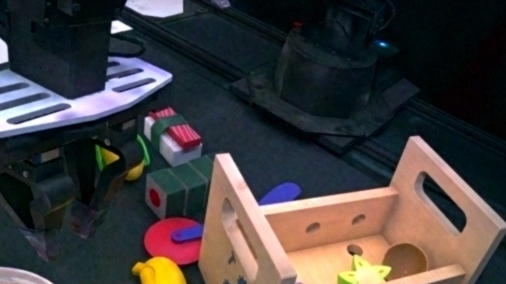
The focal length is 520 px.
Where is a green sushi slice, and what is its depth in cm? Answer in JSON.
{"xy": [173, 197], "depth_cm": 49.6}
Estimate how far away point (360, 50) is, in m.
0.668
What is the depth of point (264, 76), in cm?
74.6
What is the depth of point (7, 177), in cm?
31.0
